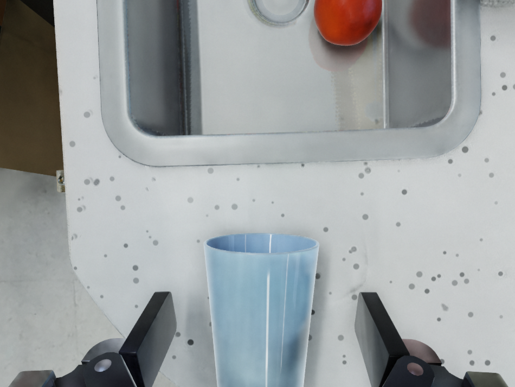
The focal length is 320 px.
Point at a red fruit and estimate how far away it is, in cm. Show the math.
Location: (358, 11)
Edges: (314, 3), (382, 3)
Size in pixels = 382 − 314 = 68 px
Physical size ≈ 4.1 cm
Depth = focal length × physical size / size in pixels = 320 × 4.1 / 68 = 19.3 cm
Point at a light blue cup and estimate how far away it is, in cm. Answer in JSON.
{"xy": [276, 291], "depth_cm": 11.6}
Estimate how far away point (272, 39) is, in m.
0.22
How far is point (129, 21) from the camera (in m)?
0.16
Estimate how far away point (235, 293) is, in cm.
11.7
